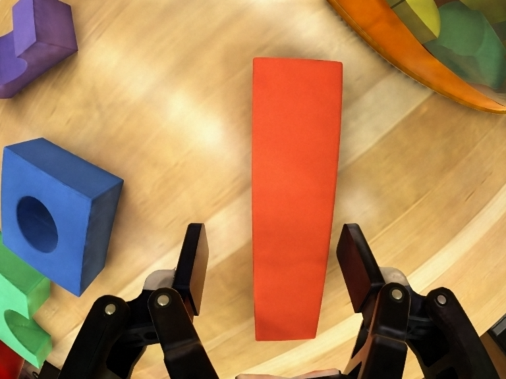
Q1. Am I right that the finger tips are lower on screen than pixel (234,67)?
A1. yes

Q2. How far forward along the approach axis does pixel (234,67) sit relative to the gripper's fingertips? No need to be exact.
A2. 5 centimeters

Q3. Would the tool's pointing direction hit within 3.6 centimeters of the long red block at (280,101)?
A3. no

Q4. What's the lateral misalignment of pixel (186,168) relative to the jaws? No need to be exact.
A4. left by 5 centimeters

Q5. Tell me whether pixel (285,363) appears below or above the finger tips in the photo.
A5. below

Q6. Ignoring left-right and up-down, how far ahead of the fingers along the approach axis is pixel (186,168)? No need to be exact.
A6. 3 centimeters

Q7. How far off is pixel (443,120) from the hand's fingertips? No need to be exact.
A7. 13 centimeters

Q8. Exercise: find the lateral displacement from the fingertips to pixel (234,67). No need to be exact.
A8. left by 2 centimeters

